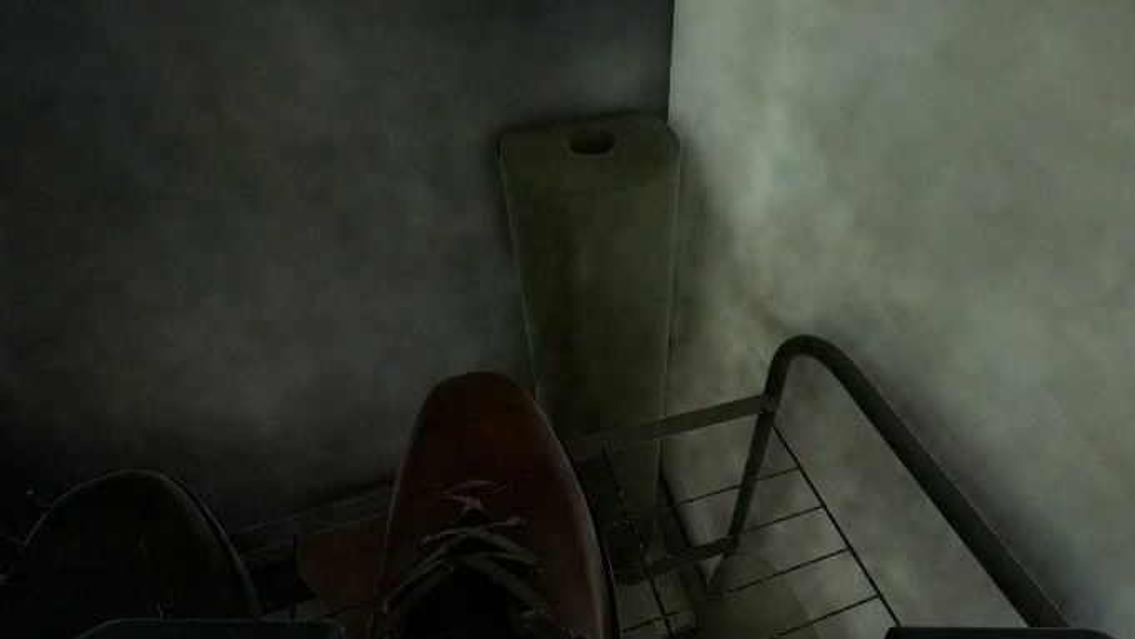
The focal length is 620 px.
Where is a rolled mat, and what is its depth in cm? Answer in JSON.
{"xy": [615, 351], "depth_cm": 54.6}
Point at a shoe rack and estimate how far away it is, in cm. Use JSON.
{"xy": [984, 546], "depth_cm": 25.2}
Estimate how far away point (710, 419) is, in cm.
39.6
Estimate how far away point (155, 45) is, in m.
0.373
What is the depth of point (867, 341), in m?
0.331
